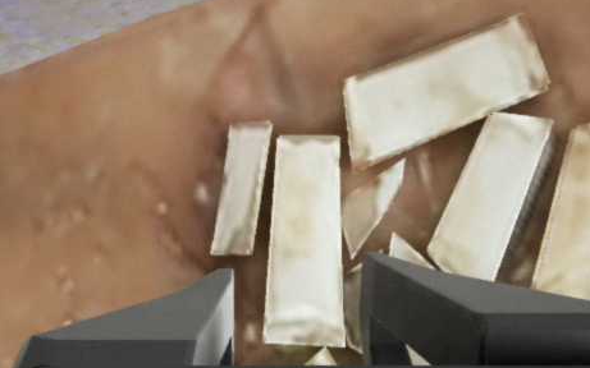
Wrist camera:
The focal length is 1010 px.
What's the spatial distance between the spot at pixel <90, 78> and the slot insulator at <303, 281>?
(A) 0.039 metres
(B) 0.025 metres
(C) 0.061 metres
C
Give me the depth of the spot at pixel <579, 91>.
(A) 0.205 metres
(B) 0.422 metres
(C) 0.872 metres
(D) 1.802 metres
A
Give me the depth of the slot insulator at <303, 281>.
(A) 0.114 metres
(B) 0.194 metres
B
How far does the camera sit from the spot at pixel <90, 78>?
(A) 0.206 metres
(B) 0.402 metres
A
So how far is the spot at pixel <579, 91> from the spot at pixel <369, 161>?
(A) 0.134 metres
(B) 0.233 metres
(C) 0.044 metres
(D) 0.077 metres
C
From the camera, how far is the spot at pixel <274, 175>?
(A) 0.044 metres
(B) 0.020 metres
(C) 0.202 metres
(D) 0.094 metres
C
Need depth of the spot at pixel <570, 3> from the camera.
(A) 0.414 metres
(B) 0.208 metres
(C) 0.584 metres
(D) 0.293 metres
B
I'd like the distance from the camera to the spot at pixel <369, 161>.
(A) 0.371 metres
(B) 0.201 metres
B
